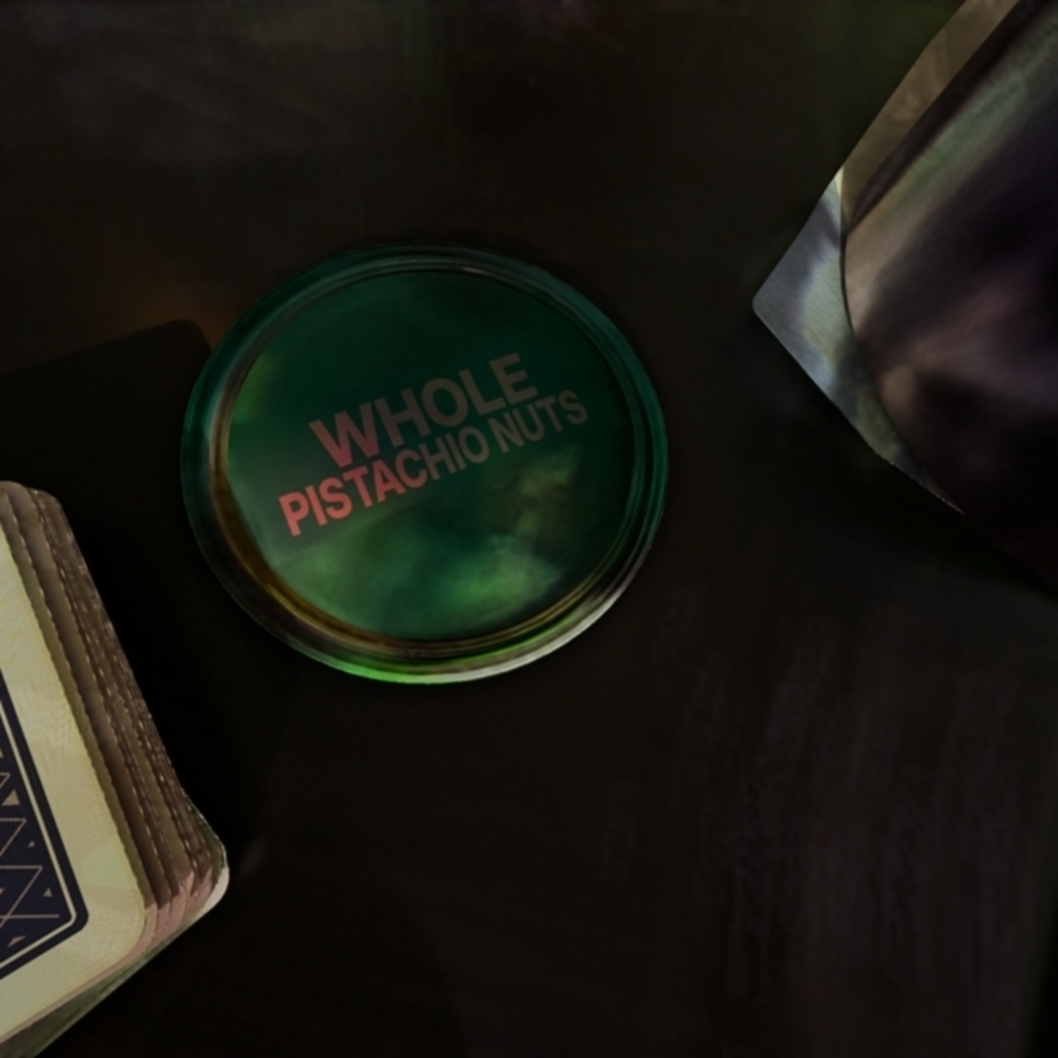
The green round lid has a width of 87 millimetres.
The depth at the green round lid is 81 millimetres.
